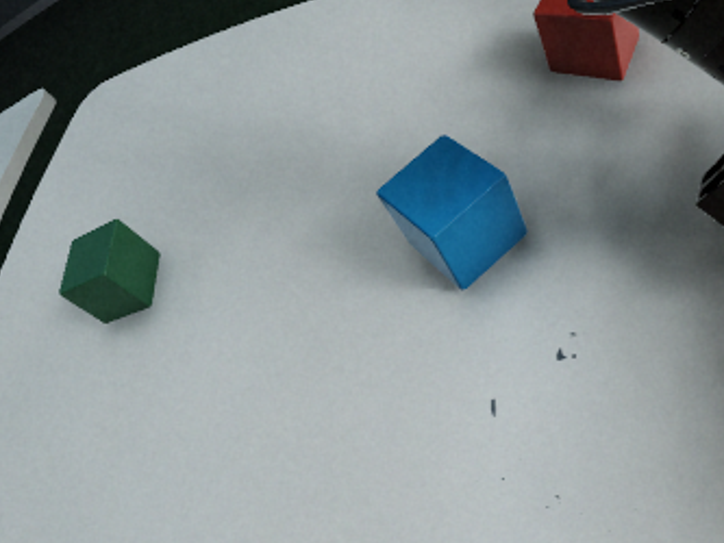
Q1. The green cube at (111, 281) is how far from the camera?
(A) 104.8 centimeters
(B) 64.4 centimeters
(C) 170.6 centimeters
(D) 39.6 centimeters
A1. D

Q2. The blue cube at (475, 222) is how far from the camera?
(A) 29.5 centimeters
(B) 41.4 centimeters
A2. A

Q3. The surface at (366, 448) is how far from the camera?
(A) 29.8 centimeters
(B) 75.7 centimeters
(C) 120.5 centimeters
(D) 47.5 centimeters
A3. A

Q4. The surface at (333, 405) is how far from the camera?
(A) 143.0 centimeters
(B) 67.6 centimeters
(C) 32.0 centimeters
(D) 15.1 centimeters
A4. C

Q5. The surface at (159, 455) is how far from the camera?
(A) 35.3 centimeters
(B) 16.4 centimeters
A5. A

Q6. The surface at (675, 507) is how far from the camera?
(A) 13.1 centimeters
(B) 22.3 centimeters
A6. B

Q7. the depth at the surface at (525, 368)?
(A) 57.2 centimeters
(B) 28.6 centimeters
(C) 229.0 centimeters
(D) 114.5 centimeters
A7. B

Q8. Tell me the distance from the viewpoint to the surface at (222, 224).
(A) 43.7 centimeters
(B) 75.3 centimeters
A8. A

